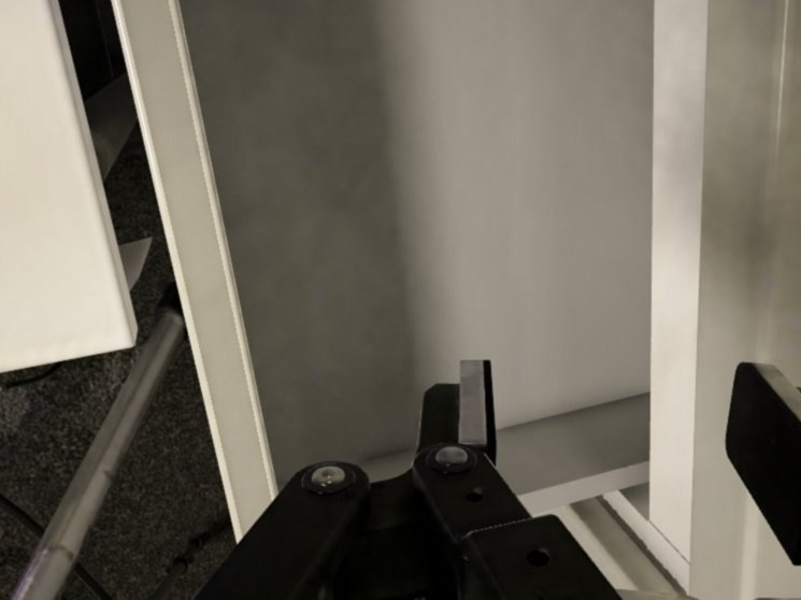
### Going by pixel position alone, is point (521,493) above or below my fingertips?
below

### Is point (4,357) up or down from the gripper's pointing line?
down

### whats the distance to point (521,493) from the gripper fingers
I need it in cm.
25.1

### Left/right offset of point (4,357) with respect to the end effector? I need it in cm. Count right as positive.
-24.1

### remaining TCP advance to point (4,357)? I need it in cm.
16.6

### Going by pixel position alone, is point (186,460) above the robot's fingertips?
no

